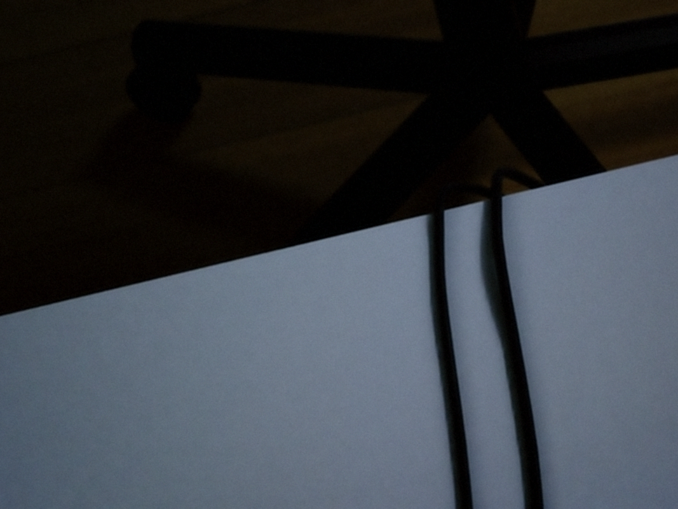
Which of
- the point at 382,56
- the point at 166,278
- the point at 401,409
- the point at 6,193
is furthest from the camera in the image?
the point at 6,193

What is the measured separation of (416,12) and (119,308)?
1.25 m

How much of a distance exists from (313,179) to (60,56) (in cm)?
29.4

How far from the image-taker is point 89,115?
2.07m

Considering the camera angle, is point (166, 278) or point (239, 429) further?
point (166, 278)

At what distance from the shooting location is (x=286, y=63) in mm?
1896

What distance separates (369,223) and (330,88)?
0.928 feet

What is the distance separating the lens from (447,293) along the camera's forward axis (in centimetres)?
80.5

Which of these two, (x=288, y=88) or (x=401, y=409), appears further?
(x=288, y=88)

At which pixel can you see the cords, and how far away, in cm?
(504, 287), 79.3 cm

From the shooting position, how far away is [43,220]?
1991mm

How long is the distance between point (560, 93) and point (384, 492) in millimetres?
1227

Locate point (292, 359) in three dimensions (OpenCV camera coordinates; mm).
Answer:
(-15, 33, 801)

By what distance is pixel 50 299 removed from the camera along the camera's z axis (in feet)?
6.33

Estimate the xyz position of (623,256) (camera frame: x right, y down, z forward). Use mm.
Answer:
(89, 1, 799)

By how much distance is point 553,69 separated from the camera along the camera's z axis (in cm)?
180.1

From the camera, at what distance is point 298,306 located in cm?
81.6

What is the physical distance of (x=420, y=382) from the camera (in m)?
0.78
